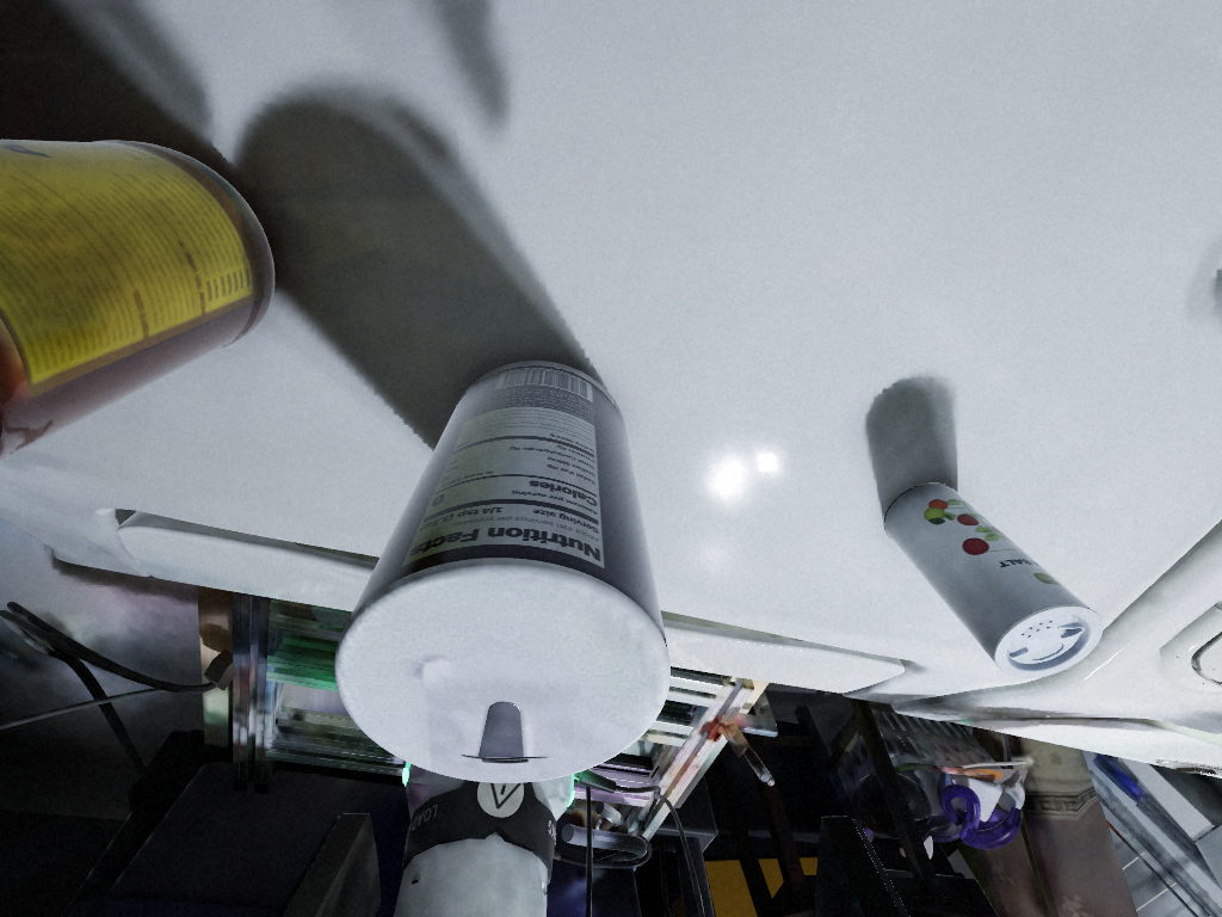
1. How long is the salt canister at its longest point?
5.2 inches
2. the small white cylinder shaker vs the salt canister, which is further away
the small white cylinder shaker
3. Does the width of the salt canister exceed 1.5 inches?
yes
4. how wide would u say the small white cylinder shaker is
1.6 inches
